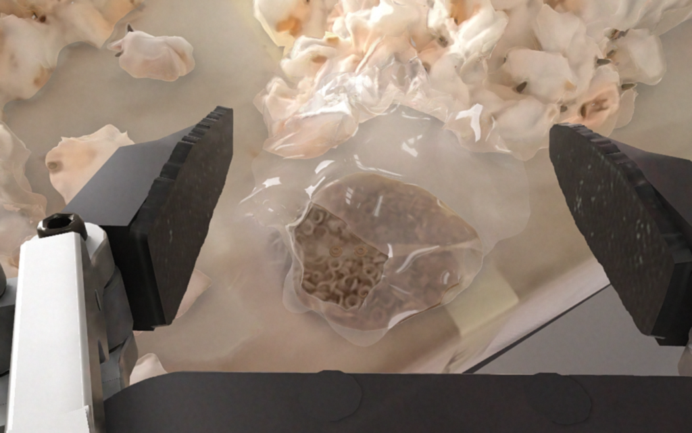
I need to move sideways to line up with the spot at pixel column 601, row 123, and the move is 16.2 cm to the right.
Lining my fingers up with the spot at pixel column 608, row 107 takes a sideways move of 16.4 cm to the right.
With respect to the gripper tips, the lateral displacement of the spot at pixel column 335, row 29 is 2.6 cm to the left.
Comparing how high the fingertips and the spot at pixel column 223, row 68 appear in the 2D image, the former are lower.
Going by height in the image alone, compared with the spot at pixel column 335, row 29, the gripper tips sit lower.
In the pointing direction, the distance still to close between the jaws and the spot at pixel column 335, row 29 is 27.9 cm.
